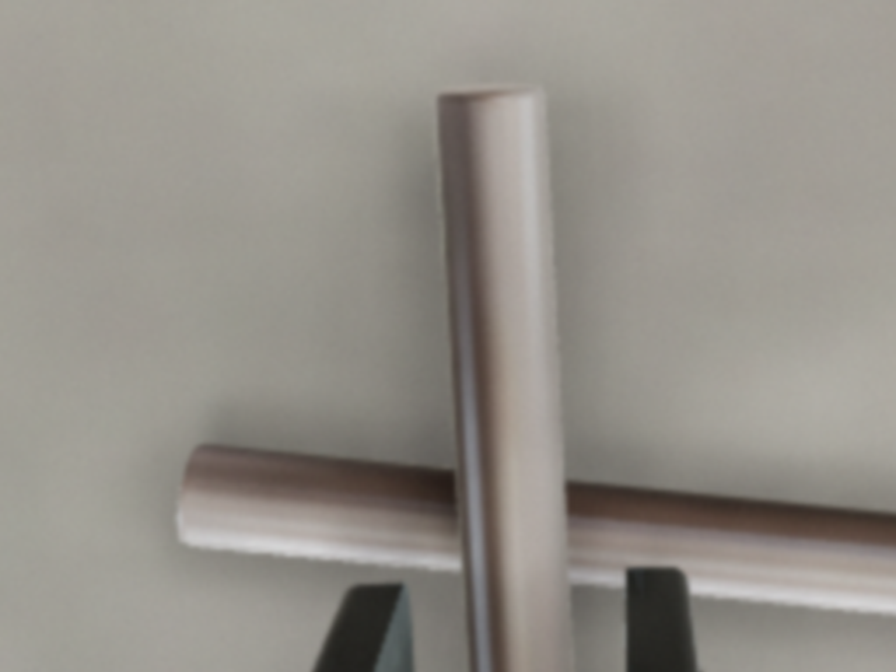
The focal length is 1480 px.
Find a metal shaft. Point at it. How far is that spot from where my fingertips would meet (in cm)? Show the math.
Where the fingertips would meet: pixel (520, 663), depth ≈ 16.2 cm
Metal shaft: pixel (498, 278), depth ≈ 15.8 cm
Forward = object depth − fingertip depth = 15.8 − 16.2 = -0.4 cm
Right of the fingertips ≈ -0.2 cm
Down from the fingertips ≈ -4.2 cm
Straight-line distance = √(forward² + right² + down²) = √((-0.4)² + (-0.2)² + (-4.2)²) = 4.2 cm
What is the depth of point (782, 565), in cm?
17.5
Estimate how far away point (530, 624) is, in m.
0.164
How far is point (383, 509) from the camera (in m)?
0.174
